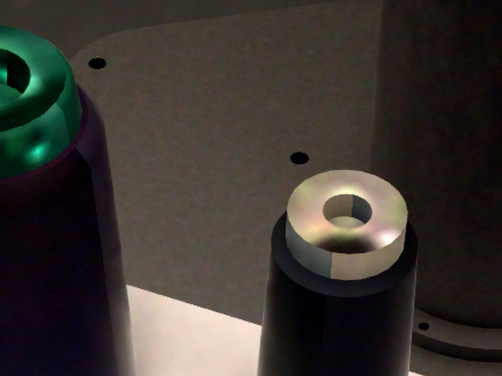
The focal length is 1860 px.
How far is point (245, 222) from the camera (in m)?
1.211
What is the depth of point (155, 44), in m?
1.335
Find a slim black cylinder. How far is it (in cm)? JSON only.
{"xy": [340, 353], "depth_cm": 43.2}
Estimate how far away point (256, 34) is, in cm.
134.5
